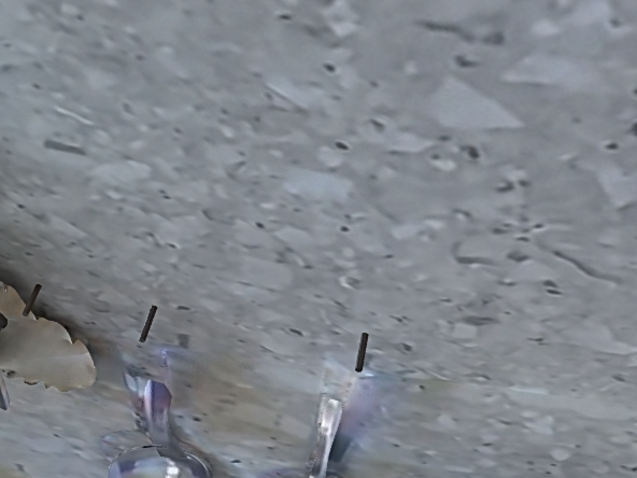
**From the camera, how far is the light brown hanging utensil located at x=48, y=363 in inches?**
20.1 inches

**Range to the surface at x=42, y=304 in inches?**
19.3 inches

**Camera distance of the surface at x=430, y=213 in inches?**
14.4 inches

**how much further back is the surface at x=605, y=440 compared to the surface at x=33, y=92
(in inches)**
5.5 inches

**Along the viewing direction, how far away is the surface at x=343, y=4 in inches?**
11.5 inches

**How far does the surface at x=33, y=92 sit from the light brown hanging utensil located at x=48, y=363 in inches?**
7.7 inches

